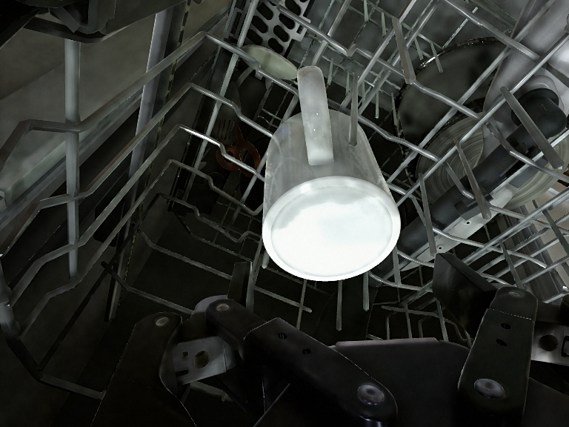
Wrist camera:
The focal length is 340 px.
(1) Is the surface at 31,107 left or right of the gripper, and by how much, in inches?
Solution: Left: 8.8 in.
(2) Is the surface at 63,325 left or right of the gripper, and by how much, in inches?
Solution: Left: 10.7 in.
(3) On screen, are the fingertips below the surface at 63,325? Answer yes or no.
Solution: No.
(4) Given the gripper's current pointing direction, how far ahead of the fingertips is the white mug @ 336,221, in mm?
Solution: Approx. 27 mm.
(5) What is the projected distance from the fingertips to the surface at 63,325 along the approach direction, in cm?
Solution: Approx. 18.6 cm.
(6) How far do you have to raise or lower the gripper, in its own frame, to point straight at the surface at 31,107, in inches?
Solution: Up: 3.1 in.
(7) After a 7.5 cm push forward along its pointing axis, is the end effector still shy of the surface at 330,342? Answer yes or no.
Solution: Yes.
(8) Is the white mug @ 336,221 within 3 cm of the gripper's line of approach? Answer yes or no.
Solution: Yes.
